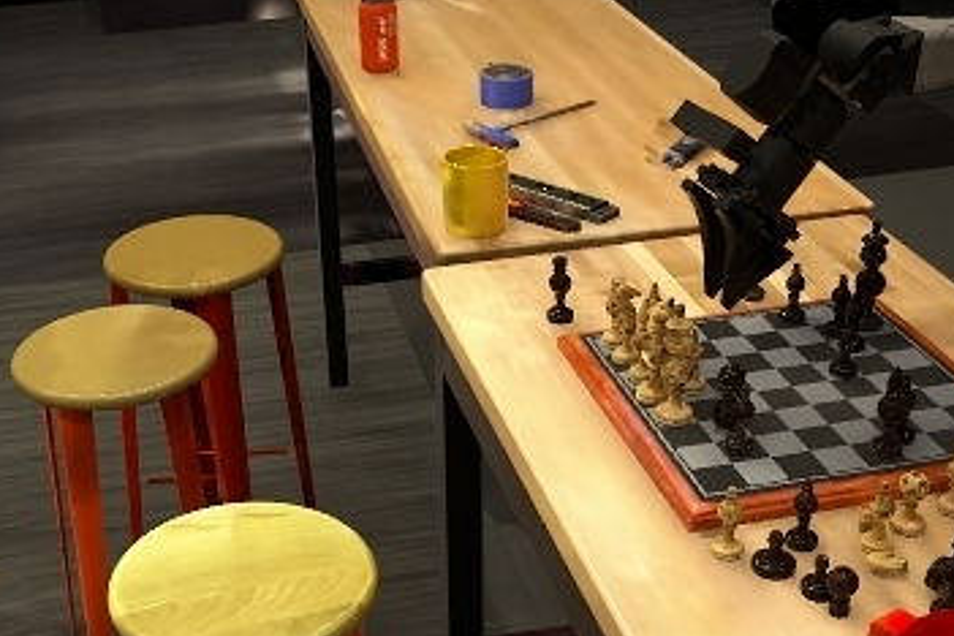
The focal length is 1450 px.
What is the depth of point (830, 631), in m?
1.172
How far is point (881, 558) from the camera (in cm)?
123.5
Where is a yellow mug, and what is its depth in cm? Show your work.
Position in the image: (474, 180)
Edges: (474, 146), (474, 238)
Span in the image = 238 - 146 = 92 px
Real span: about 12.7 cm
Distance = focal length * real span / span in the image = 1450 * 12.7 / 92 = 200.2 cm
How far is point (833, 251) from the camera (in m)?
1.806
